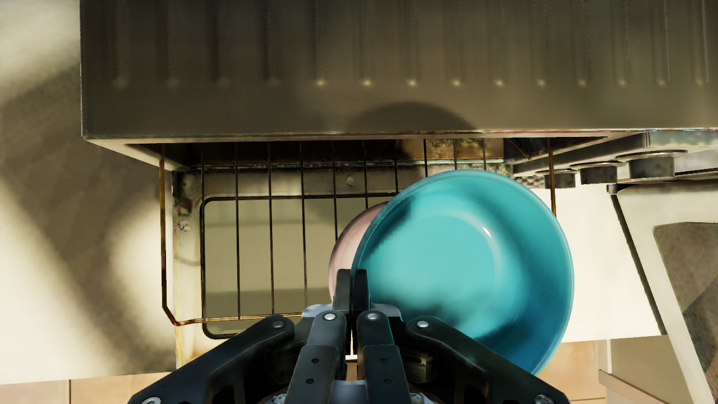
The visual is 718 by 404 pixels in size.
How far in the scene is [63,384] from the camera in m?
1.336

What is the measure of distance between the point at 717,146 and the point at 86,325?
1.945 ft

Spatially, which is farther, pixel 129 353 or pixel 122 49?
pixel 129 353

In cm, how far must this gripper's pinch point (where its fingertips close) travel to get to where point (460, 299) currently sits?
7.3

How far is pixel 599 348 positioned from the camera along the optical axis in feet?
5.060

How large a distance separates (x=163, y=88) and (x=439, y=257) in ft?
0.603

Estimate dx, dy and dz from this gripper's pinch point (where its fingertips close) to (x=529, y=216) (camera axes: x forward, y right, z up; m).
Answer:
(0.019, 0.091, 0.033)

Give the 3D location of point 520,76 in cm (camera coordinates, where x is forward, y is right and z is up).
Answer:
(28.7, 10.3, 8.0)

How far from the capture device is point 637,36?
11.76 inches

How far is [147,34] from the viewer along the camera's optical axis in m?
0.258

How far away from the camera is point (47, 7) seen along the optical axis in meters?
0.492

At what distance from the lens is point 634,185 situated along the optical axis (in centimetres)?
55.1

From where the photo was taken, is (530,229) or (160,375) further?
(160,375)

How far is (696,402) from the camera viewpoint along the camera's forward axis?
0.541m

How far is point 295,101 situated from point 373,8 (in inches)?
2.98

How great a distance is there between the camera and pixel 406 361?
16.2cm

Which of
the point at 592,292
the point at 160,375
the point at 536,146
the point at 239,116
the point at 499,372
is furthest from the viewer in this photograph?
the point at 160,375

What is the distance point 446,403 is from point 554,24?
24.8 centimetres

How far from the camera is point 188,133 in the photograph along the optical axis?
0.851 feet

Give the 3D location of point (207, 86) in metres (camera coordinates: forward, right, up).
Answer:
(0.261, -0.088, 0.067)

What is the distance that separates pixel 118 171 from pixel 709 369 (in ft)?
2.253

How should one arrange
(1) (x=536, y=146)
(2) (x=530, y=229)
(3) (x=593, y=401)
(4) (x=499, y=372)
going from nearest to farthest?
(4) (x=499, y=372)
(2) (x=530, y=229)
(1) (x=536, y=146)
(3) (x=593, y=401)

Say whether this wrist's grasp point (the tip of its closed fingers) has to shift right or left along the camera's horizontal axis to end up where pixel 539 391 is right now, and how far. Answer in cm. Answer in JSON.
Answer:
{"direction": "right", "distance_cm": 5.5}

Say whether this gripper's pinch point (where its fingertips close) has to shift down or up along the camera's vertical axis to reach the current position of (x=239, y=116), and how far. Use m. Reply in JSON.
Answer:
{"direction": "up", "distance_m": 0.091}

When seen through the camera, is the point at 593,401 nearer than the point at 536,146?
No

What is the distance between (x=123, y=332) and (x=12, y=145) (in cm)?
23.3

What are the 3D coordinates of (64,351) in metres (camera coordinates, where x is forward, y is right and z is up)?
(0.483, -0.316, -0.160)
